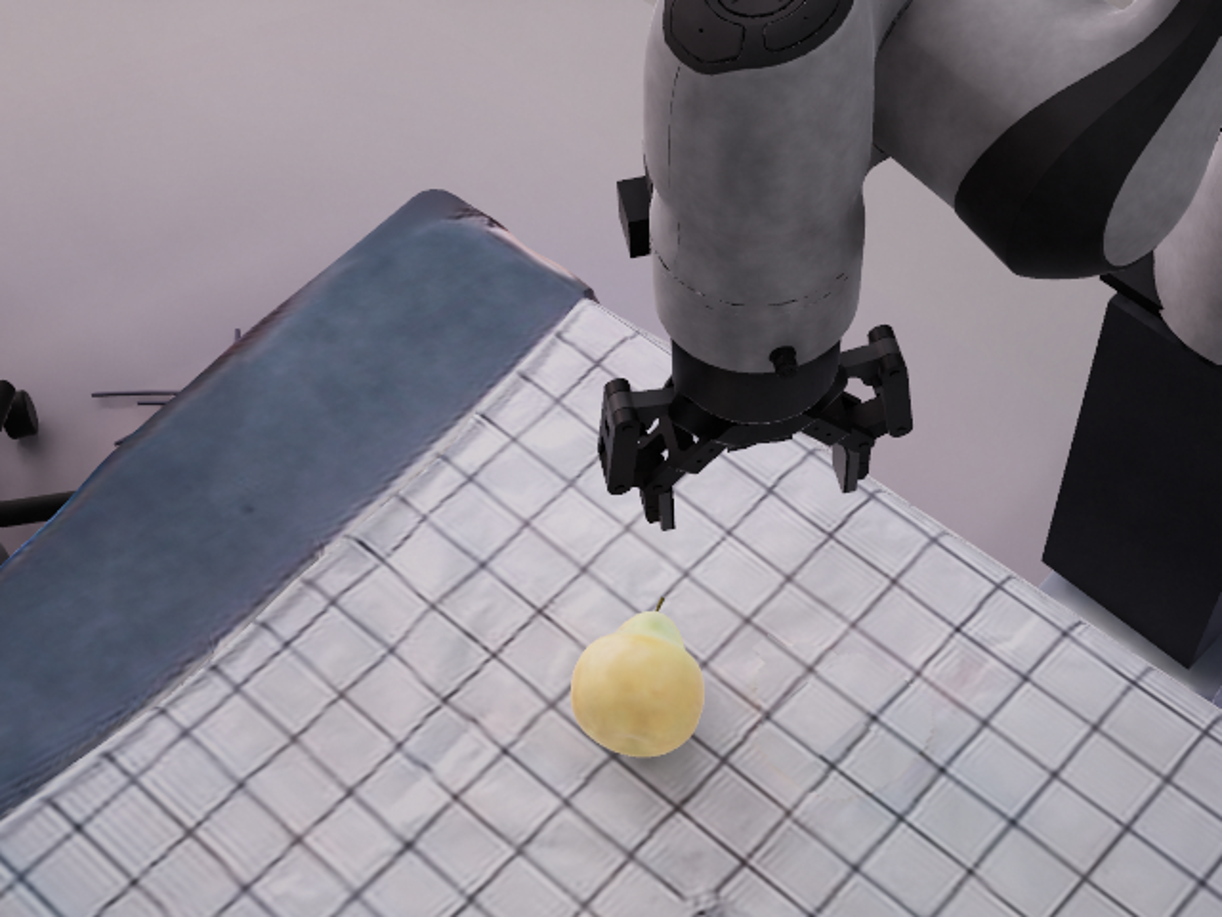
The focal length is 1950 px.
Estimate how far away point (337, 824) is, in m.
1.088
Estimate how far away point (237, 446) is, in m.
1.233
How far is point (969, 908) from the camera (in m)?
1.043
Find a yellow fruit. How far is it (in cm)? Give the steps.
Pixel: (655, 673)
Endpoints: (607, 634), (668, 752)
Apparent size = √((668 - 607)² + (752 - 634)²) = 133 px
Actual size ≈ 7.3 cm
Distance from the camera = focal length · actual size / apparent size = 1950 · 7.3 / 133 = 107.0 cm
